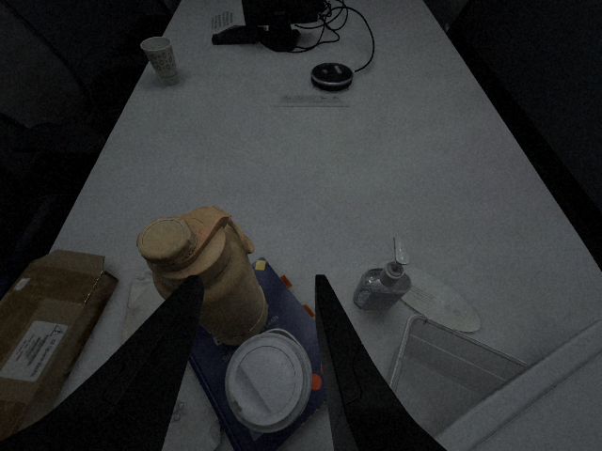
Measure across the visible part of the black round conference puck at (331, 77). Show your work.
True size ≈ 13.1 cm
Opposite edges: (311, 77), (352, 77)
Apparent size = 352 − 311 = 41 px
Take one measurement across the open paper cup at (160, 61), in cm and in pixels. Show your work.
True size ≈ 7.3 cm
Opposite edges: (152, 66), (173, 54)
Apparent size = √((173 − 152)² + (66 − 54)²) = 24 px
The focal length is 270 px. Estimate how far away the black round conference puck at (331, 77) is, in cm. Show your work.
Depth = focal length × true size ÷ apparent size = 270 × 13.1 ÷ 41 = 86.3 cm
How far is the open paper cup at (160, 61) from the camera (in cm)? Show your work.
Depth = focal length × true size ÷ apparent size = 270 × 7.3 ÷ 24 = 82.1 cm
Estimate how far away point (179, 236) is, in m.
0.206
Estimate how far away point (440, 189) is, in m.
0.637
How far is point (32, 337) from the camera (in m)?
0.398
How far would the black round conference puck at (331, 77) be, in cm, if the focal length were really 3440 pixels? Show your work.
Depth = focal length × true size ÷ apparent size = 3440 × 13.1 ÷ 41 = 1099.1 cm
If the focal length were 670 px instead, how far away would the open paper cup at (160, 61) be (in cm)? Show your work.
Depth = focal length × true size ÷ apparent size = 670 × 7.3 ÷ 24 = 203.8 cm
